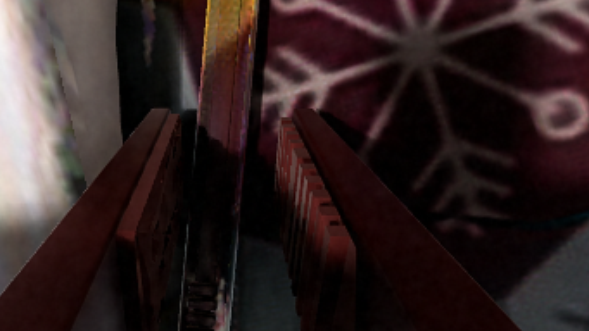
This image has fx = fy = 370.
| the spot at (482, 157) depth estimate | 92 millimetres |
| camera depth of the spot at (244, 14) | 77 millimetres |
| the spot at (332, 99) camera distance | 89 millimetres |
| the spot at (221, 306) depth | 74 millimetres |
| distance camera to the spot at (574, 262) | 92 millimetres |
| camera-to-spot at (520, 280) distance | 91 millimetres |
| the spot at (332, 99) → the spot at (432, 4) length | 29 millimetres |
